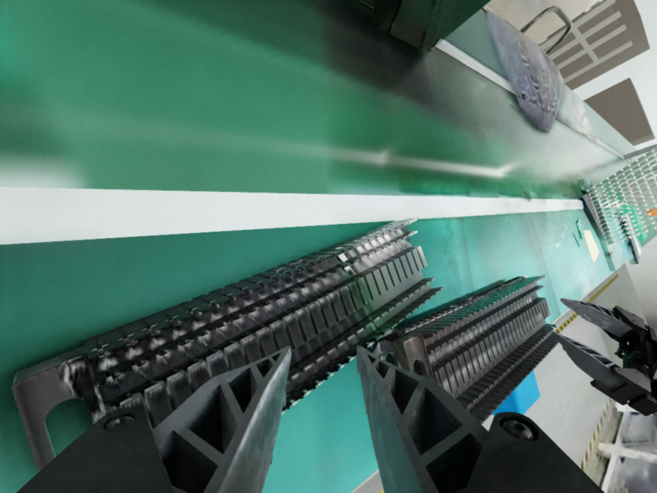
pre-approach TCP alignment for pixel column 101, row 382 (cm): left by 15.0, down by 5.0
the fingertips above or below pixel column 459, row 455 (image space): above
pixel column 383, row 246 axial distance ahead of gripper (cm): 26.4
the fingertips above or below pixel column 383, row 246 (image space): below
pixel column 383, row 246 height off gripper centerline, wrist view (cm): up by 2.0
